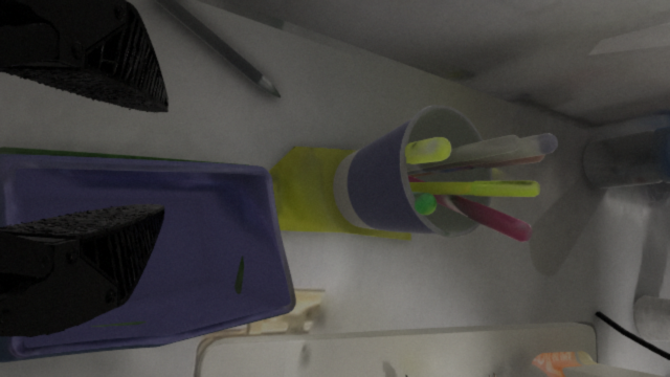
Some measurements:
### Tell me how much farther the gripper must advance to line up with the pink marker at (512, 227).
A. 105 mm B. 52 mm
A

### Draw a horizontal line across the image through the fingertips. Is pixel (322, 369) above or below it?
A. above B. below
B

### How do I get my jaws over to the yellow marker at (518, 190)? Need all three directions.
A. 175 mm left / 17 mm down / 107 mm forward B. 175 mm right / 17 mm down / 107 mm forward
B

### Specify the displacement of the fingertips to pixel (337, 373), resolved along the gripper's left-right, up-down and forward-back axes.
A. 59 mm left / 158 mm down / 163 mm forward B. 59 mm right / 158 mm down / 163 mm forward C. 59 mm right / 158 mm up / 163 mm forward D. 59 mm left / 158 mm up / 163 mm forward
B

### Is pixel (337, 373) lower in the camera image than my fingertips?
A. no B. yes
B

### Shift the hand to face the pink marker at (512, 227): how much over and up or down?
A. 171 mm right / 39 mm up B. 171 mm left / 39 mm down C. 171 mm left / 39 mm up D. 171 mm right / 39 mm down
D

